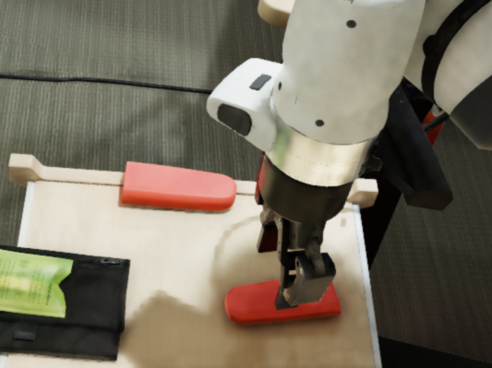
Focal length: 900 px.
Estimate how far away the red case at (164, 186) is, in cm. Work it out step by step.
Real size ≈ 11.4 cm
Endpoints: (123, 182), (236, 194)
Apparent size = sqrt((236 - 123)^2 + (194 - 182)^2) = 114 px
Distance from the camera = focal length * real size / apparent size = 900 * 11.4 / 114 = 90.0 cm
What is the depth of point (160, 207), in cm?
91.2
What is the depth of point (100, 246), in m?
0.871
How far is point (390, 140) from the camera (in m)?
0.718
